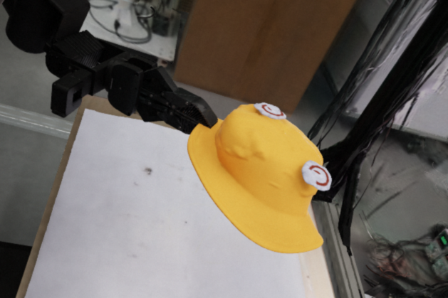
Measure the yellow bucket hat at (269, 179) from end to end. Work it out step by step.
True size: about 20.3 cm
Opposite edges: (215, 124), (315, 227)
Size in pixels = sqrt((315 - 215)^2 + (227 - 124)^2) = 144 px
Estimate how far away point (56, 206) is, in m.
0.867
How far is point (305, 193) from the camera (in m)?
0.556
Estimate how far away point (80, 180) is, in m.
0.931
